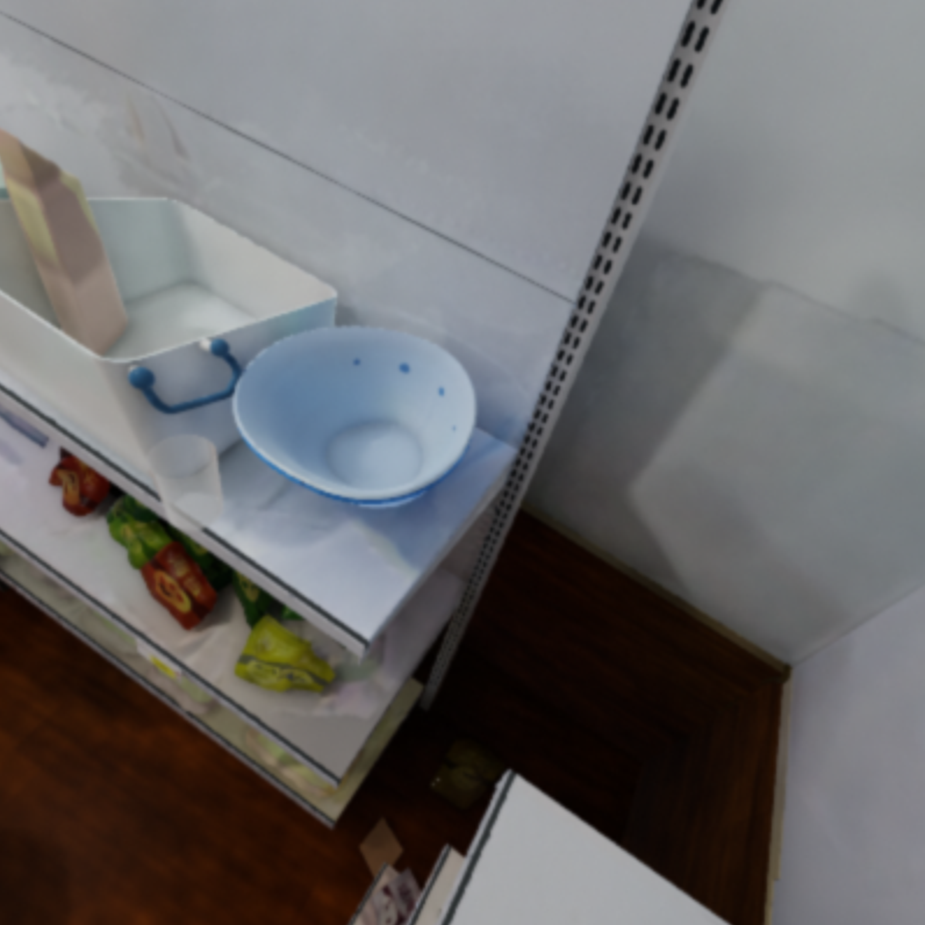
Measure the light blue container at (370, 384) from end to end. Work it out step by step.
Actual size ≈ 22.8 cm
Opposite edges: (234, 413), (475, 413)
Size in pixels = 475 − 234 = 241 px
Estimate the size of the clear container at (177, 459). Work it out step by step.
Actual size ≈ 9.3 cm
Opposite edges: (178, 437), (193, 529)
Size in pixels = √((193 − 178)² + (529 − 437)²) = 93 px
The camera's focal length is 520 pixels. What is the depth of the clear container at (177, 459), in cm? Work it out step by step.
Depth = focal length × actual size ÷ size in pixels = 520 × 9.3 ÷ 93 = 52.0 cm
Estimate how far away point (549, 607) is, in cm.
130.5
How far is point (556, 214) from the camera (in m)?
0.521
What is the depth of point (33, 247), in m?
0.553
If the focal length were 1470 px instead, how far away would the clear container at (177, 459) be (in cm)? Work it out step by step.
Depth = focal length × actual size ÷ size in pixels = 1470 × 9.3 ÷ 93 = 147.0 cm
